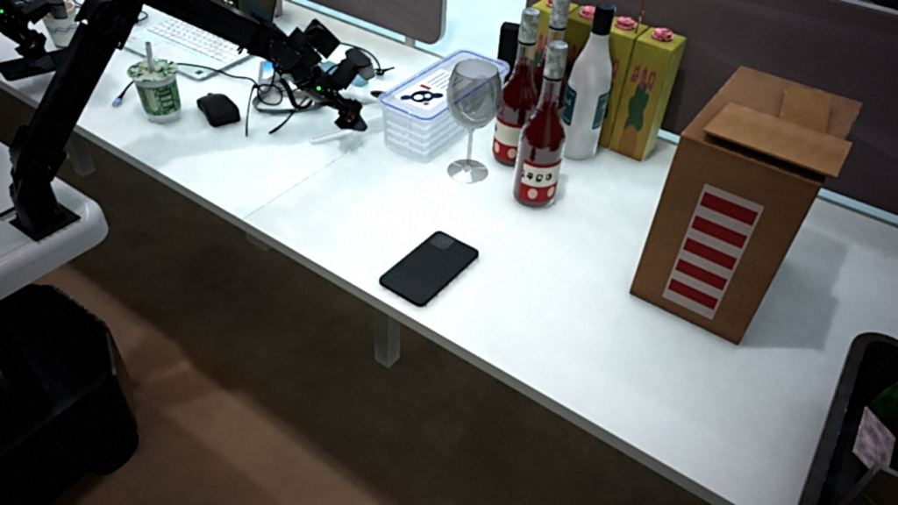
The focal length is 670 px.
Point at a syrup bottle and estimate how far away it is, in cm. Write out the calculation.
Location: (547, 155)
Endpoints: (532, 207), (556, 40)
Size in pixels = sqrt((556 - 532)^2 + (207 - 40)^2) = 169 px
Physical size ≈ 29.4 cm
Distance from the camera = focal length * physical size / size in pixels = 670 * 29.4 / 169 = 116.6 cm
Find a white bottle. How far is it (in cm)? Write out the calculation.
Location: (590, 96)
Endpoints: (571, 160), (608, 2)
Size in pixels = sqrt((608 - 571)^2 + (160 - 2)^2) = 162 px
Physical size ≈ 30.0 cm
Distance from the camera = focal length * physical size / size in pixels = 670 * 30.0 / 162 = 124.1 cm
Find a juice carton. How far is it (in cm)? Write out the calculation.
Location: (653, 86)
Endpoints: (626, 156), (664, 28)
Size in pixels = sqrt((664 - 626)^2 + (156 - 28)^2) = 134 px
Physical size ≈ 25.4 cm
Distance from the camera = focal length * physical size / size in pixels = 670 * 25.4 / 134 = 127.0 cm
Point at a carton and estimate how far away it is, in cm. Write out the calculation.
Location: (709, 202)
Endpoints: (681, 318), (794, 82)
Size in pixels = sqrt((794 - 681)^2 + (318 - 82)^2) = 262 px
Physical size ≈ 36.8 cm
Distance from the camera = focal length * physical size / size in pixels = 670 * 36.8 / 262 = 94.1 cm
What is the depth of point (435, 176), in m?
1.259
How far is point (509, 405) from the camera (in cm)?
177.1
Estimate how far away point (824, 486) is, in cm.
81.2
